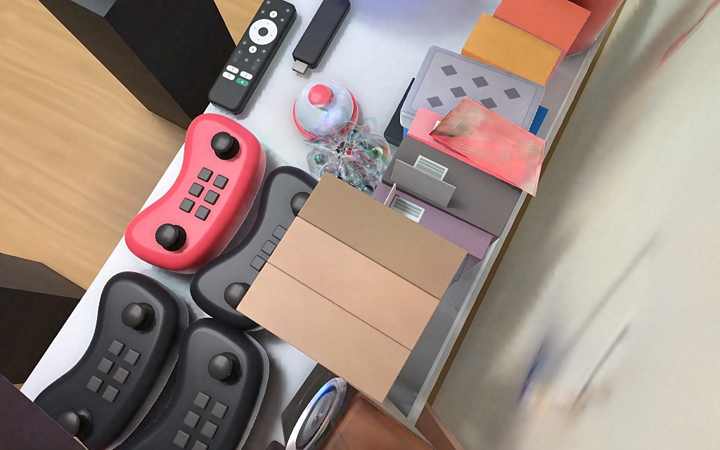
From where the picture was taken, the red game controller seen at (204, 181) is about 44.1 cm away.
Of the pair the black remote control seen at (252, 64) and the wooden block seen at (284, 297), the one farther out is the black remote control.
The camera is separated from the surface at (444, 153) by 35.6 cm.
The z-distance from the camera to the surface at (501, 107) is 39.1 cm.
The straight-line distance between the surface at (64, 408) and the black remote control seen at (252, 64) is 35.2 cm.
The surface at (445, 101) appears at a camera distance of 39.5 cm.
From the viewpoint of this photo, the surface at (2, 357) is 64.8 cm away.
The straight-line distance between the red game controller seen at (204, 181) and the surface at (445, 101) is 22.2 cm.
